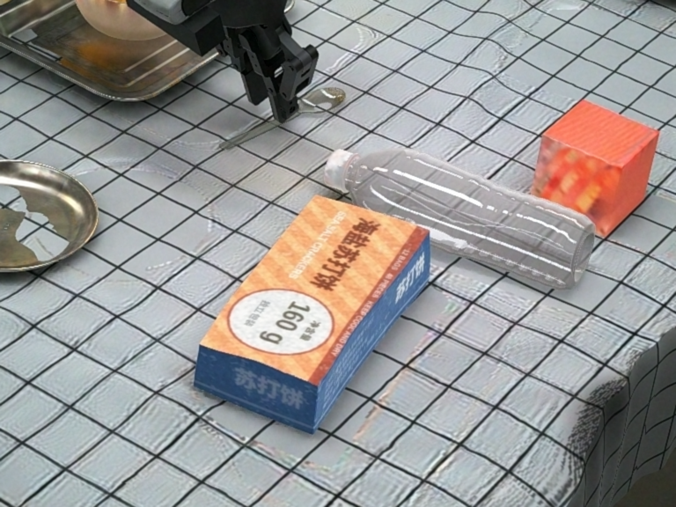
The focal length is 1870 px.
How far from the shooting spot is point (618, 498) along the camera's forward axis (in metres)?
1.456

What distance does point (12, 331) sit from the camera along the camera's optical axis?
1.327 m

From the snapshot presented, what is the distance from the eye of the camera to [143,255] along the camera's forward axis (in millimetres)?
1411

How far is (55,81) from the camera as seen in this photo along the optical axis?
1590mm

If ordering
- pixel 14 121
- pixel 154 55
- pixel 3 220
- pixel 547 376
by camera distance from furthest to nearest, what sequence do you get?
pixel 154 55 > pixel 14 121 > pixel 3 220 > pixel 547 376

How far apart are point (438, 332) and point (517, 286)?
9.0 cm

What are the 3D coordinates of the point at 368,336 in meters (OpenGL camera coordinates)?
(0.022, -0.059, -1.326)

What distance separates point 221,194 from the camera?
148.4cm

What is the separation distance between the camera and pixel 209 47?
139.6cm

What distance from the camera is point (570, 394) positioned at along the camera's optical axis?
1325mm

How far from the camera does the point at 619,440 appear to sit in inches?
53.72

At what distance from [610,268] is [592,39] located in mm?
359

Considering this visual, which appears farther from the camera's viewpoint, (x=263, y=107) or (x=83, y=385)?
(x=263, y=107)

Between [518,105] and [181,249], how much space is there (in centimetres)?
37.0

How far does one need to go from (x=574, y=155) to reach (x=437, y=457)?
0.319 meters

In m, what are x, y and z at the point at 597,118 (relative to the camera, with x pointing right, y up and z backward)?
(0.209, 0.109, -1.502)

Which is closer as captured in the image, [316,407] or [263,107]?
[316,407]
